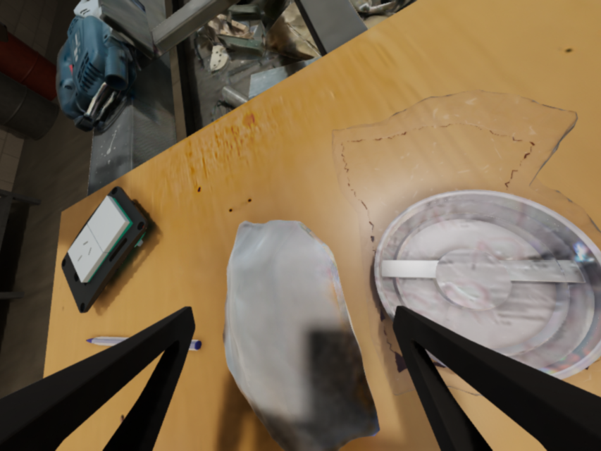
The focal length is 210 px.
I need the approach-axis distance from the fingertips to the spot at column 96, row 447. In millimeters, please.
24 millimeters

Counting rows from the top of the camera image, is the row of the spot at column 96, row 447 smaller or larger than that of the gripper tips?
larger

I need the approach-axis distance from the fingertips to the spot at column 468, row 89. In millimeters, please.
106 millimeters

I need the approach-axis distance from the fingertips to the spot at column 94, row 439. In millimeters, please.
28 millimeters

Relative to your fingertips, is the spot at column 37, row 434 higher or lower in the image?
lower

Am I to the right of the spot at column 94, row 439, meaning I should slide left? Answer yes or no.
yes

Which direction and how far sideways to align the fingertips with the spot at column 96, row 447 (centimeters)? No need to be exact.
left 17 centimeters

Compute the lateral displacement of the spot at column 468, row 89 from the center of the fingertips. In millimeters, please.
right 134 millimeters

